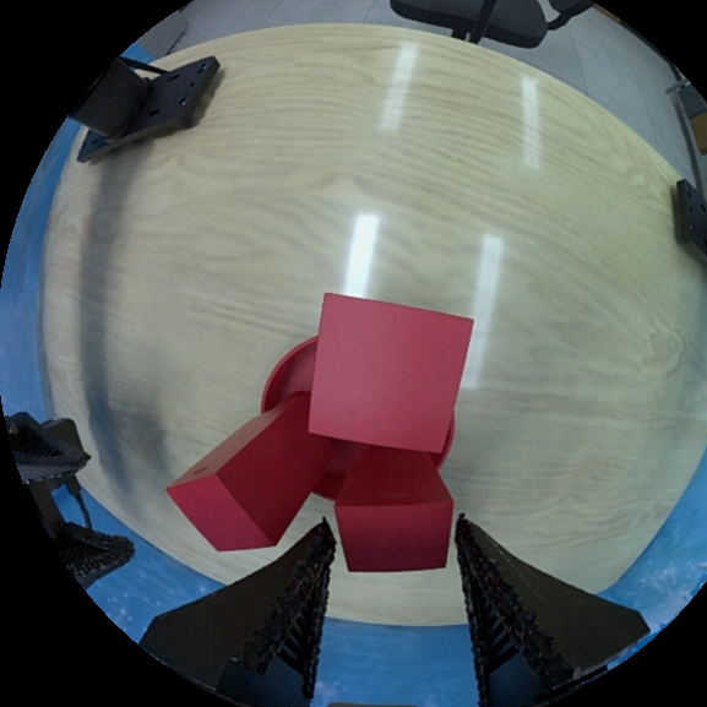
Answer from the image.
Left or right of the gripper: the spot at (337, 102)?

The answer is left.

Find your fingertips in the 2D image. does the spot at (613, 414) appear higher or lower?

The spot at (613, 414) is higher in the 2D image.

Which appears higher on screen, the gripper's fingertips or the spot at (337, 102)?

In the image, the spot at (337, 102) appears higher than the gripper's fingertips.

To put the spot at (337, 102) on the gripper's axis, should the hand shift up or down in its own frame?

Move the gripper up.

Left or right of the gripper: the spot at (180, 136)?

The answer is left.

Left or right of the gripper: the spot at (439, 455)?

The answer is right.

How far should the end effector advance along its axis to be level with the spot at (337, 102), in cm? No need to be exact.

Something like 8 cm.

